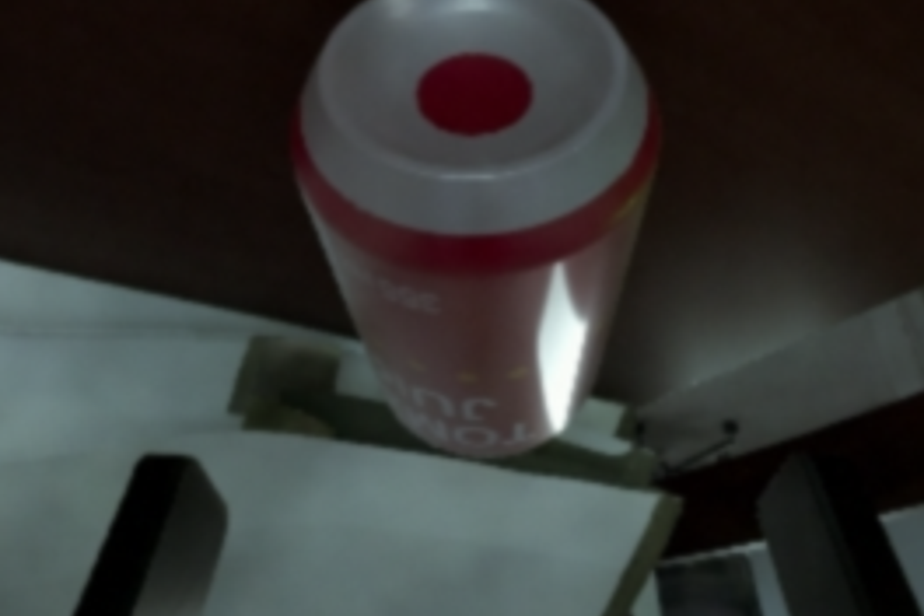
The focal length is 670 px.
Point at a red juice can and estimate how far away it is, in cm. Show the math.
Pixel: (523, 124)
Opposite edges: (290, 156), (629, 253)
Size in the image = √((629 − 290)² + (253 − 156)²) = 353 px
Actual size ≈ 6.0 cm
Depth = focal length × actual size ÷ size in the image = 670 × 6.0 ÷ 353 = 11.4 cm
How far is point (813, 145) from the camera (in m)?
0.176
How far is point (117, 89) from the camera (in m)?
0.155
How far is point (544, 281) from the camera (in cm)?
10.7
